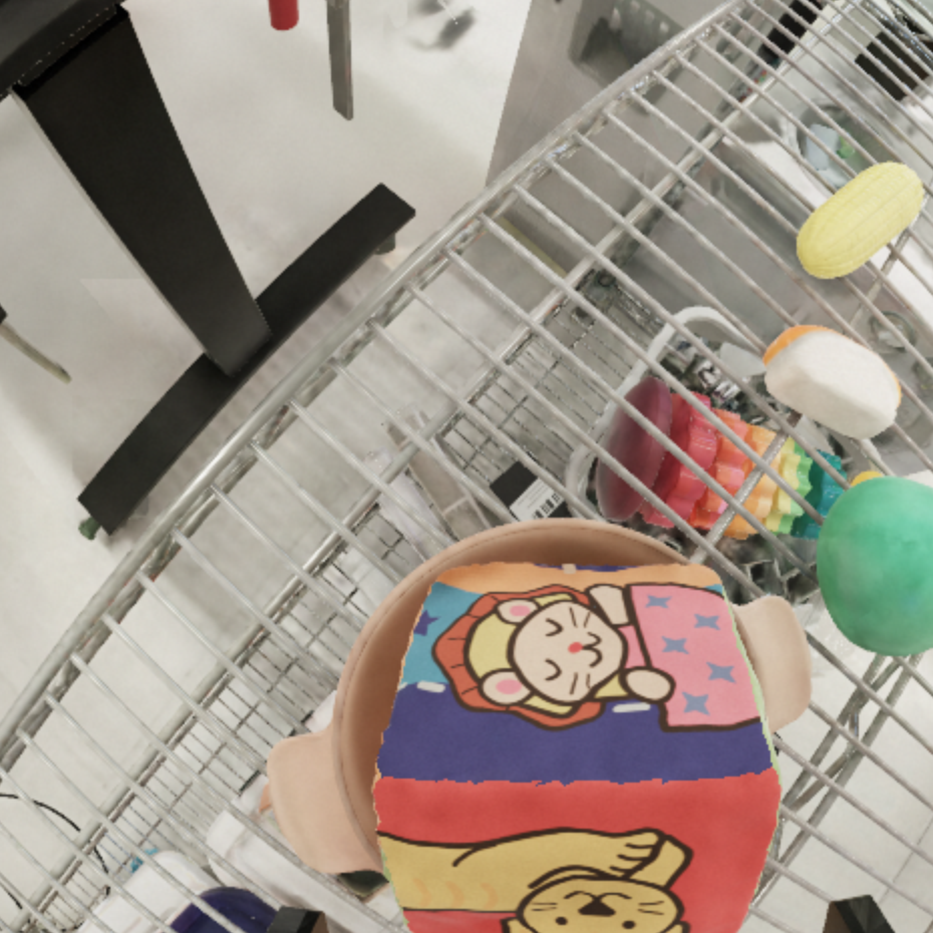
Would the yellow toy corn at [875, 221] remain out ahead of the end effector after it moves 9 centimetres forward? Format: JSON
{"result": true}
How far is the cube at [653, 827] from my fingertips? I need it in centimeters. Format: JSON
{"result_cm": 2.2}
In the wrist camera image, what side-to-side and up-down translation aligns the tool tip with the yellow toy corn at [875, 221]? I need it in centimeters. Format: JSON Count right and down as positive.
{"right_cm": 13.4, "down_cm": -17.6}
How much farther forward along the gripper's axis is the green ball at [911, 558] than the fingertips? I need it in centimeters. Format: JSON
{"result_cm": 10.2}
Relative to my fingertips, how far to the side is the green ball at [911, 558]? I need it in centimeters. Format: JSON Count right as positive.
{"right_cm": 11.8}
to point at point [530, 663] how must the gripper move in left right and up down
I need it in centimeters. Format: JSON Count right and down as positive.
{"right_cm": -0.9, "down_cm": -4.0}
